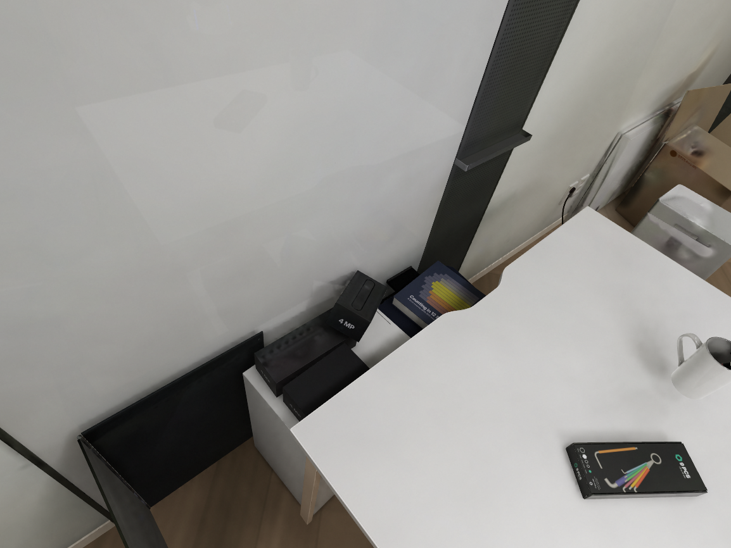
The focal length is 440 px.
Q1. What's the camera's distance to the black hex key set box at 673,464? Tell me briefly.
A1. That's 35.4 inches.

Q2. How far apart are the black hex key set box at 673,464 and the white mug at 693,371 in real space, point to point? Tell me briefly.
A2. 7.6 inches

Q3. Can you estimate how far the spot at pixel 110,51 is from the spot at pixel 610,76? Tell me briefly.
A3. Roughly 66.3 inches in a straight line.

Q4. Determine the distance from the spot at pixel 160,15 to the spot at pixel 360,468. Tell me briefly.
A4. That's roughly 31.1 inches.

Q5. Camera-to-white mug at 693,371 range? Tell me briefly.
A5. Maybe 36.7 inches.

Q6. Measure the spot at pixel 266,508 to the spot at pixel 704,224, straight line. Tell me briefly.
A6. Estimated: 81.2 inches.

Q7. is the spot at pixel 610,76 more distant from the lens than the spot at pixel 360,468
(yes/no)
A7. Yes.

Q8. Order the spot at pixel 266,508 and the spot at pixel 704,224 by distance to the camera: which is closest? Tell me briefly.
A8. The spot at pixel 266,508, by the look of it.

